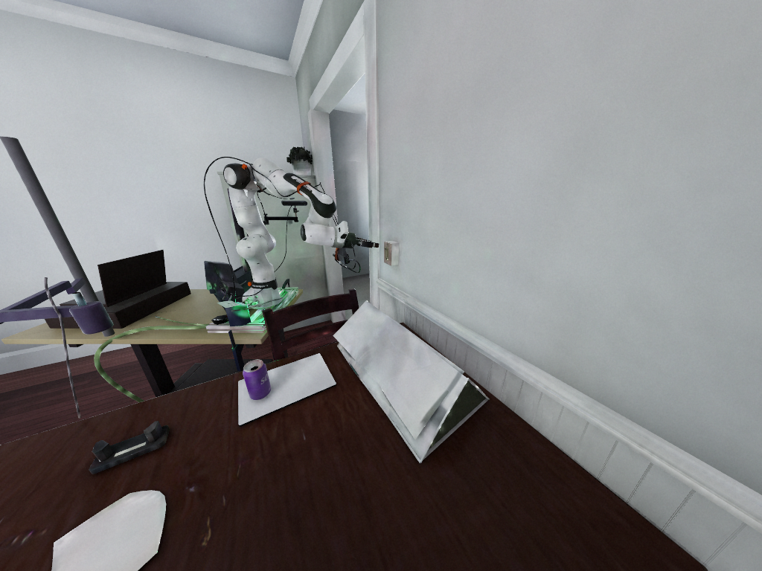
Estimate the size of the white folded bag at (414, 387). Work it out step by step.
True size ≈ 55.7 cm
Edges: (350, 318), (454, 430)
Size in pixels = √((454 - 350)² + (430 - 318)²) = 153 px
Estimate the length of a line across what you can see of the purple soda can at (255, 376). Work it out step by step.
True size ≈ 12.8 cm
Edges: (252, 360), (261, 399)
Size in pixels = √((261 - 252)² + (399 - 360)²) = 40 px
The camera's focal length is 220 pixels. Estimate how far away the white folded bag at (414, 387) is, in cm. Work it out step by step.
Depth = focal length · true size / size in pixels = 220 · 55.7 / 153 = 80.1 cm
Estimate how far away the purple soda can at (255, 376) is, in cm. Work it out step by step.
Depth = focal length · true size / size in pixels = 220 · 12.8 / 40 = 70.4 cm
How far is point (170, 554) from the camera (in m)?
0.415
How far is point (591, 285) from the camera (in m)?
0.479
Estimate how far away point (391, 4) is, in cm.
85.2
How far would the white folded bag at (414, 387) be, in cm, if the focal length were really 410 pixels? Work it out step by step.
Depth = focal length · true size / size in pixels = 410 · 55.7 / 153 = 149.3 cm
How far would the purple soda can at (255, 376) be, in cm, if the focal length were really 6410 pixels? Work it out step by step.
Depth = focal length · true size / size in pixels = 6410 · 12.8 / 40 = 2051.2 cm
